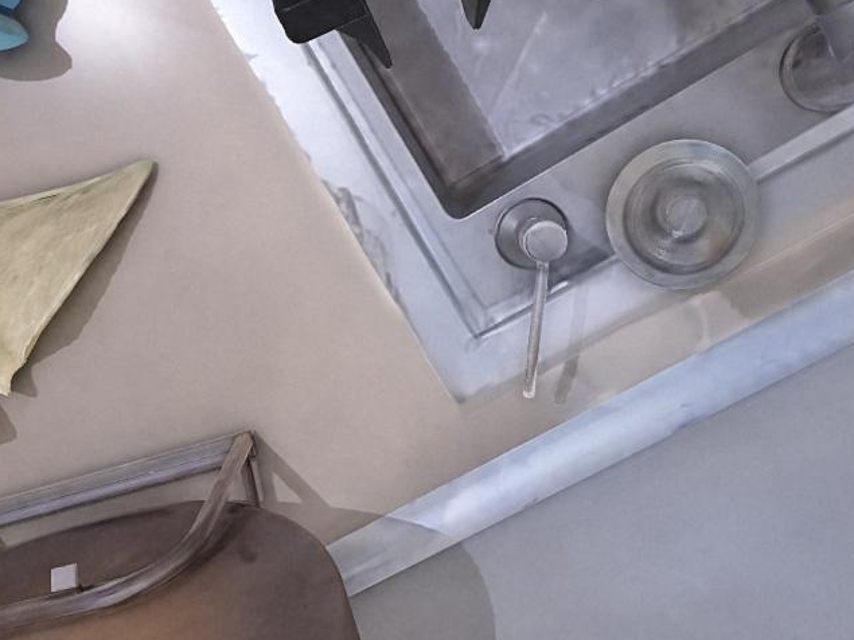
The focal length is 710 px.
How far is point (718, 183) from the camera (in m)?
0.408
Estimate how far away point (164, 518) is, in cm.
43.9
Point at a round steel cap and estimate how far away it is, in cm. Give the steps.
Location: (662, 202)
Opposite edges: (605, 214), (762, 214)
Apparent span = 762 - 605 = 157 px
Actual span ≈ 8.7 cm
Depth = focal length * actual span / apparent span = 710 * 8.7 / 157 = 39.3 cm
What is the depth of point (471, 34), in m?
0.639
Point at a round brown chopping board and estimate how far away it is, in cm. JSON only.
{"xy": [205, 560], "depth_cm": 36.5}
